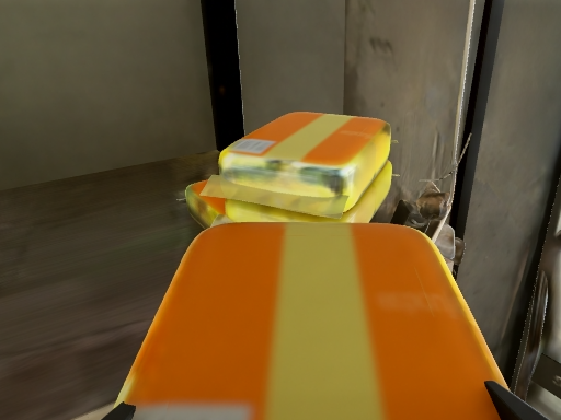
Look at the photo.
| left-right and up-down from the gripper's centerline to the orange yellow sponge pack at (335, 170) | 1.5 cm to the right, then 0.4 cm up |
| the orange yellow sponge pack at (335, 170) forward separation from the gripper tips along the tool axis | 14.8 cm |
